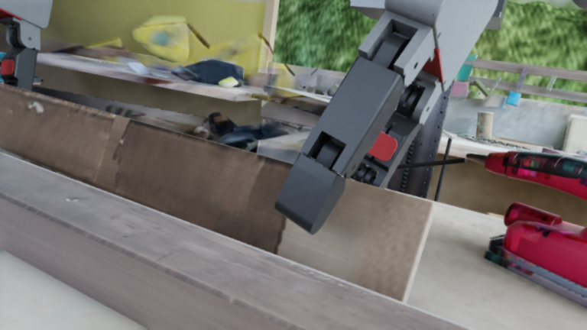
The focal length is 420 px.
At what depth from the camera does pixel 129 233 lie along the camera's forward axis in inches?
12.58

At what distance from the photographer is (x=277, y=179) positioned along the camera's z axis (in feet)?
1.39

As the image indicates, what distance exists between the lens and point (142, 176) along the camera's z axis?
49.4 centimetres

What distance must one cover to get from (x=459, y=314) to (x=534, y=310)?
8.6 cm

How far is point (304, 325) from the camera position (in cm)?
23.6

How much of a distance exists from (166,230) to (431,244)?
337 millimetres

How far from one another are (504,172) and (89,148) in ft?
1.72

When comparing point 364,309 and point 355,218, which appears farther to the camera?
point 355,218

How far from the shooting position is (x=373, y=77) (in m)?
0.32

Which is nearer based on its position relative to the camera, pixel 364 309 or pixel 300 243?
pixel 364 309

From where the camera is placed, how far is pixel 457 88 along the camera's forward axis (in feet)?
7.04

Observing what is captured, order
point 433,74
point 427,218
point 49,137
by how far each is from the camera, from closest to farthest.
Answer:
point 427,218 < point 433,74 < point 49,137

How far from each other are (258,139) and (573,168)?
1931 mm

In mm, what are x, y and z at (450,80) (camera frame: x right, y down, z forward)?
(171, -92, 454)

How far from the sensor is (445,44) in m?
0.36

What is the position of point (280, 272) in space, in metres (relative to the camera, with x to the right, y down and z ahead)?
(-0.009, 0.075, 0.293)

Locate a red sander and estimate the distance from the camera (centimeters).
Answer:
[546,263], 44.7 centimeters

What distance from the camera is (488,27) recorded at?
97.1cm
